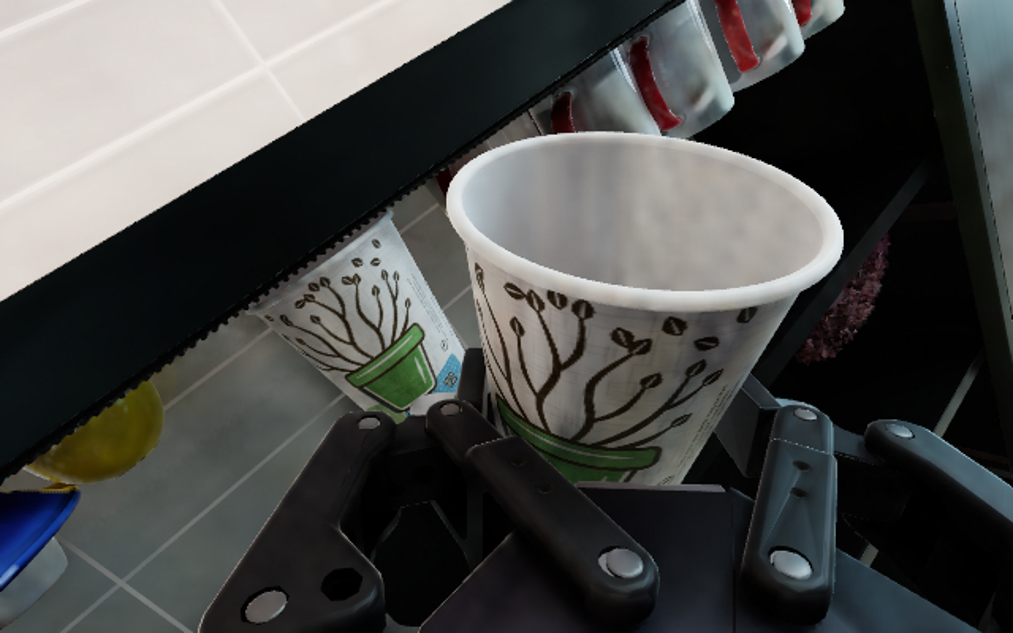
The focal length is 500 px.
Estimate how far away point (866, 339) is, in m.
0.80
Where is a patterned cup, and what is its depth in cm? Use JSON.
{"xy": [624, 231], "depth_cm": 16.8}
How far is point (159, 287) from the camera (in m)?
0.19
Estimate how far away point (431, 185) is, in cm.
52.7
